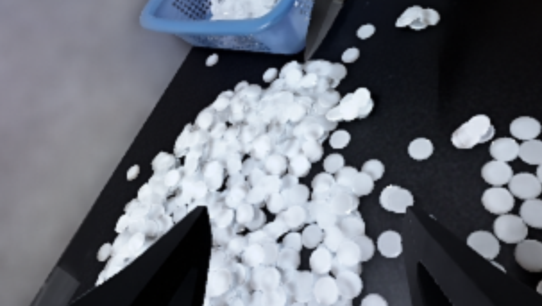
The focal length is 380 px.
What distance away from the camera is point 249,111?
0.33m

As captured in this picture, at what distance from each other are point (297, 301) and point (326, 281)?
0.083 feet

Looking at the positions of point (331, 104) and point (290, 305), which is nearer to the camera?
point (290, 305)

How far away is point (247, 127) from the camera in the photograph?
31.1cm

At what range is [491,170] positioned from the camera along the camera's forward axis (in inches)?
8.43

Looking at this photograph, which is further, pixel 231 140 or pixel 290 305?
pixel 231 140

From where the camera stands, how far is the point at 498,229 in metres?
0.20

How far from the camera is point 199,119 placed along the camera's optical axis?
1.133ft

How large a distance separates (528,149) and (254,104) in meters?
0.20

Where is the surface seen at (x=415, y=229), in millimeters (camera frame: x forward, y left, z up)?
(97, -37, -19)

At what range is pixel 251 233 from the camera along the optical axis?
27.8 centimetres

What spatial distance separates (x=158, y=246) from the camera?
0.09 metres

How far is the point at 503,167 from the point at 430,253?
6.24 inches

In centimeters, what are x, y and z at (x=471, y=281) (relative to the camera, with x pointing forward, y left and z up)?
(6.8, -3.6, -2.3)

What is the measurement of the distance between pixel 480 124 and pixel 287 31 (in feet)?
0.56

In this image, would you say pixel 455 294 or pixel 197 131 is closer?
pixel 455 294

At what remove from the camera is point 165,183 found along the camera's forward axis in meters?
0.33
